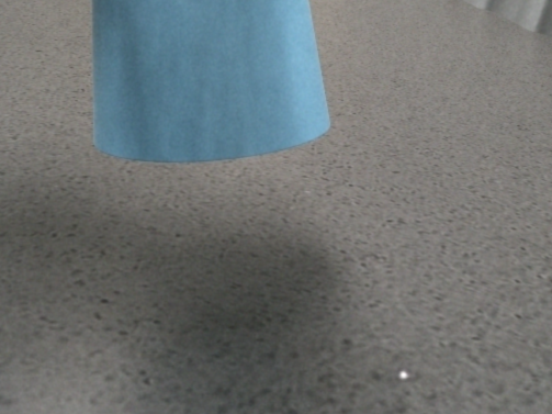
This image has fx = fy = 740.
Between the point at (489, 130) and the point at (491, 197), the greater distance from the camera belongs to the point at (489, 130).
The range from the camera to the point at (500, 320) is 10 inches.
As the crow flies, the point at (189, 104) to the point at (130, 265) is 4 inches.
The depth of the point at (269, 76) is 8 inches.
